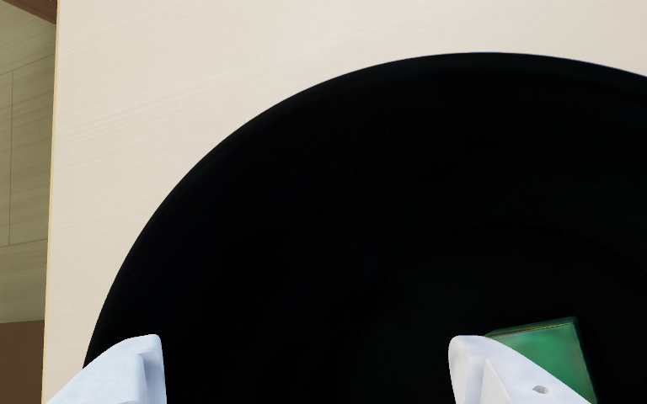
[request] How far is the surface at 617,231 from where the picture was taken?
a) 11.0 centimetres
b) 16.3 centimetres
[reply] a)
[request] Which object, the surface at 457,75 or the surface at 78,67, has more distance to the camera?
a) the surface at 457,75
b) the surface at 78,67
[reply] b)
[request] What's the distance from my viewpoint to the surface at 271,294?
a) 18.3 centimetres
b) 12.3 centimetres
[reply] b)
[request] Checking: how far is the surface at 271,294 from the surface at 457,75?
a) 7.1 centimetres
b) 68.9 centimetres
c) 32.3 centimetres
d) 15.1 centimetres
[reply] a)
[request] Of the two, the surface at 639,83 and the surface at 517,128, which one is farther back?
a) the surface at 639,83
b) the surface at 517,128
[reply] b)
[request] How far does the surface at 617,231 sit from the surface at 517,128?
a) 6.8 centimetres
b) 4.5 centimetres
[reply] b)
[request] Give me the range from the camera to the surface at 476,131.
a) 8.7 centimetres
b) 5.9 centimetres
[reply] a)
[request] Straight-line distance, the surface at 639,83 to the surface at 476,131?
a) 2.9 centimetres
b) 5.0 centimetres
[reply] a)
